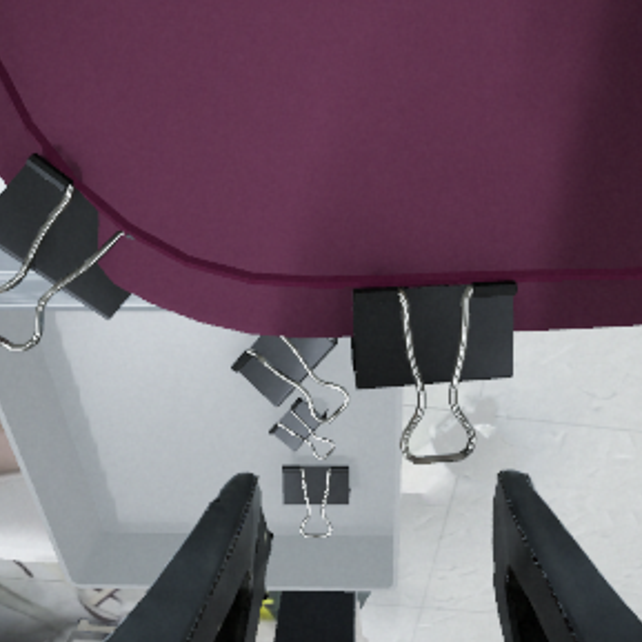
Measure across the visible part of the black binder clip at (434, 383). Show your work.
Physical span ≈ 2.4 cm
Opposite edges: (434, 287), (434, 464)
Apparent span = 464 - 287 = 177 px
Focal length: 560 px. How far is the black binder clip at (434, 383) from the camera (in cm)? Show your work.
Distance = focal length · physical span / apparent span = 560 · 2.4 / 177 = 7.6 cm
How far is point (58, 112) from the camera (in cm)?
7.0
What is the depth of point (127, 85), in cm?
6.9
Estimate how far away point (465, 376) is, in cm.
7.5
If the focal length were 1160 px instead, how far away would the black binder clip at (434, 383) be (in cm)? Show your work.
Distance = focal length · physical span / apparent span = 1160 · 2.4 / 177 = 15.7 cm
